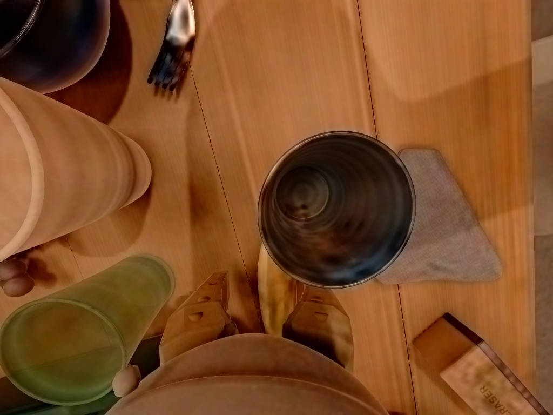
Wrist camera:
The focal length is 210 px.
TCP lateral offset to the metal cup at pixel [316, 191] (millimeters; use signs: + is left):
-46
required lateral move for the spot at pixel [168, 253]:
left
vertical aim offset for the metal cup, gripper frame (millimeters; use signs: + is down):
-82
